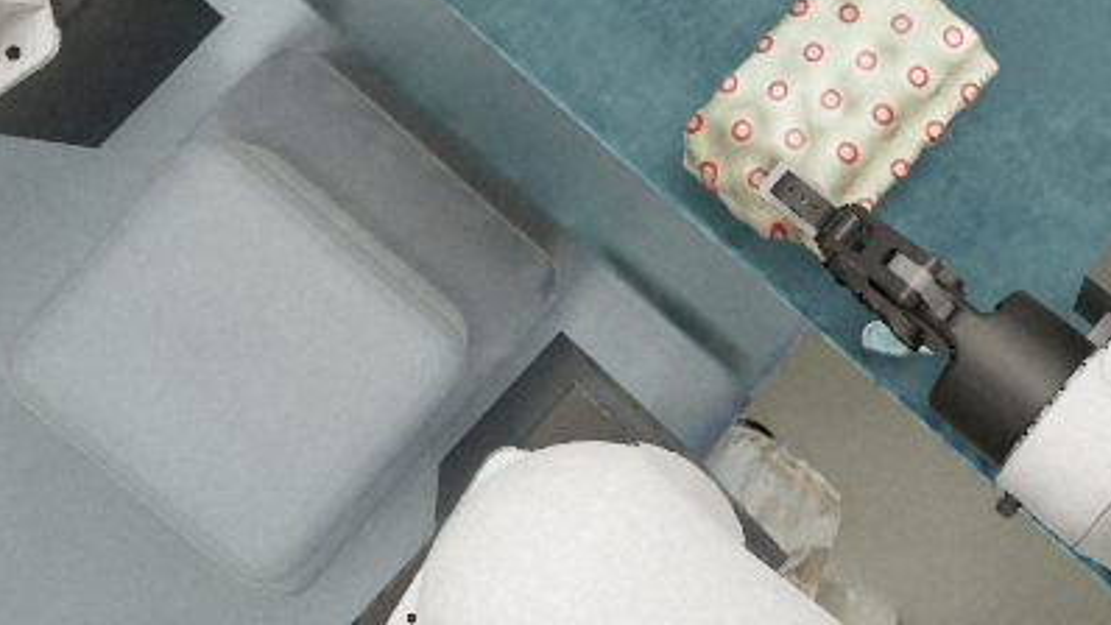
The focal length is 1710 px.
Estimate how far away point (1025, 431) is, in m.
0.784
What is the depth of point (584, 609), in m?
0.525
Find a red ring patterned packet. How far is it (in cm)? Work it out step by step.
Location: (822, 87)
Edges: (761, 39), (906, 170)
Apparent size = √((906 − 761)² + (170 − 39)²) = 195 px
Real size ≈ 9.9 cm
Depth = focal length × real size / apparent size = 1710 × 9.9 / 195 = 86.8 cm
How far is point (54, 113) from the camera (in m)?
1.114
